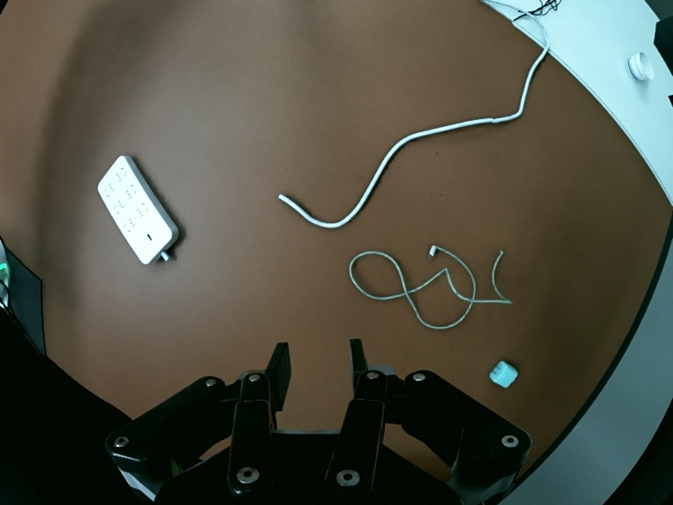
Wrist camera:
Q: Please say whether the white charger cable at 434,247 lies to the right of the robot's hand. Yes or no?
A: Yes
Q: In this image, is the power strip cord at 428,132 less than 750 millimetres from the tips of the fingers? Yes or no?
A: Yes
Q: For the tool to point directly at the white power strip at 144,223, does it move up or down in the camera picture?
A: Up
Q: What left/right and up/down correction puts the spot at pixel 194,202 dead ahead of the jaws?
A: Left by 220 millimetres / up by 100 millimetres
Q: Left of the end effector or right of it, where's the white power strip at 144,223?
A: Left
Q: How far does the TCP still need to travel forward to reach the level of the white charger cable at 434,247?
A: 289 millimetres
Q: My fingers vs the spot at pixel 210,276: how far apart, left to right?
A: Left by 201 millimetres
